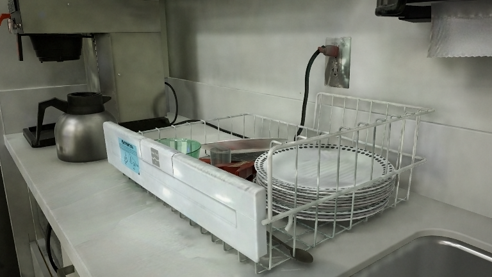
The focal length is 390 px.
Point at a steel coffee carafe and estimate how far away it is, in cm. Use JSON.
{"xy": [73, 129], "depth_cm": 99.5}
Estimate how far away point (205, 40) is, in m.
1.38
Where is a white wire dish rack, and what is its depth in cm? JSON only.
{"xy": [220, 209], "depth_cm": 54.3}
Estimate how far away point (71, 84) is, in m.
1.43
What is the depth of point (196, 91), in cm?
146.2
